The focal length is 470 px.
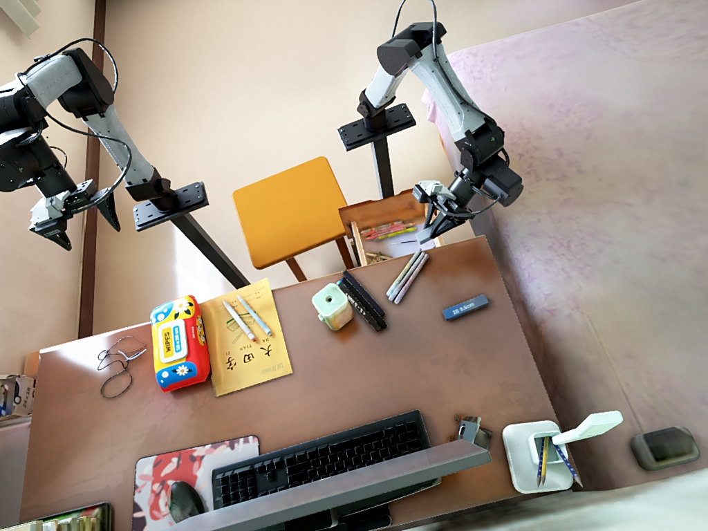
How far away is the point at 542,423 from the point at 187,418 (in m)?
0.762

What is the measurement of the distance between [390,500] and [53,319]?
160.9 cm

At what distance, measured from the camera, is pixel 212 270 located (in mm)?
2123

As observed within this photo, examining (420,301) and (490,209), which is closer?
(420,301)

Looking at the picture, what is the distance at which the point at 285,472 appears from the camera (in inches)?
37.91

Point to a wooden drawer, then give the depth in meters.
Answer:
[375,211], 1.418 meters

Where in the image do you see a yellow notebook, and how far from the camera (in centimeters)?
[238, 357], 111.1 centimeters

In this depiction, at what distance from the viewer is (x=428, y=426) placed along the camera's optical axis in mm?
984

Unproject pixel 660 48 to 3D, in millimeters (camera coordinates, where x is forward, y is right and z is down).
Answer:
(1655, 1073, -758)

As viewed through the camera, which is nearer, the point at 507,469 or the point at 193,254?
the point at 507,469

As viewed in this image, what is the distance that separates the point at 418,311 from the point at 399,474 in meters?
0.525

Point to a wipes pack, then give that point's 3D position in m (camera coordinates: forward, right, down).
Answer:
[174,323], at (1.109, -0.421, 0.135)

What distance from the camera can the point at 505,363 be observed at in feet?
3.329

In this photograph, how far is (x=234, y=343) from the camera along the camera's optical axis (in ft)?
3.699

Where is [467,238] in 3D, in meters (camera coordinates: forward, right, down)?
(2.000, 0.478, -0.115)

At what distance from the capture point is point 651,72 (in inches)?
63.66

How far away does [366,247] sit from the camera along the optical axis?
1.478 m

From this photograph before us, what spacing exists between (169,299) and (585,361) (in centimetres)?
166.0

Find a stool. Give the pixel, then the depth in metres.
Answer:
[285, 207], 1.679 metres

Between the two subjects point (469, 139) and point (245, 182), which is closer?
point (469, 139)

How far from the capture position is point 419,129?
7.510ft

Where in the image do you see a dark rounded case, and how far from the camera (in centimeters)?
(682, 446), 108.9 centimeters
